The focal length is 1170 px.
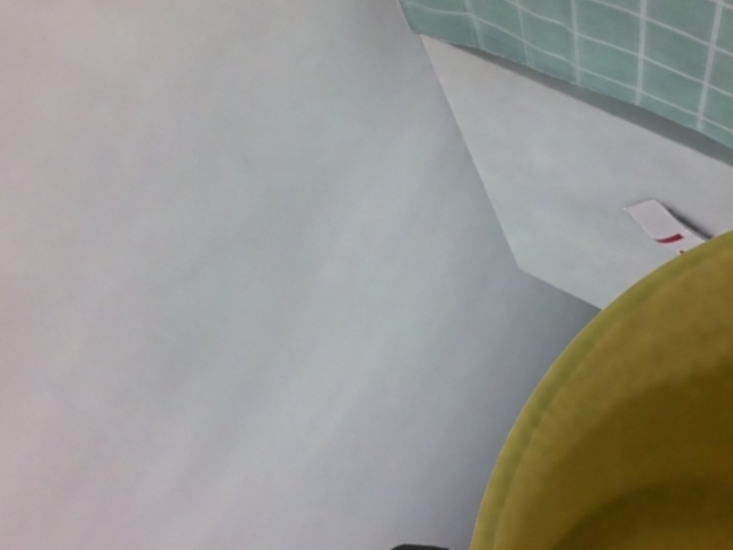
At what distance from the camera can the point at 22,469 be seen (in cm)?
60.6

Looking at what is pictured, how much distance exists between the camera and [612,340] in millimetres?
99

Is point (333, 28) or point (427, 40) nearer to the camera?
point (333, 28)

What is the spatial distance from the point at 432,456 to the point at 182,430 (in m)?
1.019

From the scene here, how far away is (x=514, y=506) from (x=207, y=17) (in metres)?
0.490

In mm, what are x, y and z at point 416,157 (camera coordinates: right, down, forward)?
(41, -97, 966)

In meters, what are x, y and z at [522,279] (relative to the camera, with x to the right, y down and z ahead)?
(0.232, 0.007, 1.733)

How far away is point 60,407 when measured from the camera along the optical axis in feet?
2.008

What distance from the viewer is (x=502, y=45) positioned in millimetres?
748

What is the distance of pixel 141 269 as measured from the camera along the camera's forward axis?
0.621 metres

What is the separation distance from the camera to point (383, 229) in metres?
0.980

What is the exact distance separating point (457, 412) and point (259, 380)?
945 mm

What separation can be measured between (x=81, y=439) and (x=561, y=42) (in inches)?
14.14

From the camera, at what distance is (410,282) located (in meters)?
1.145

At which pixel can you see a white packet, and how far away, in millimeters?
(647, 217), 903 millimeters

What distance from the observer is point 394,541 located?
183.0cm

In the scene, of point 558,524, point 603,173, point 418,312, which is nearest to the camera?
point 558,524
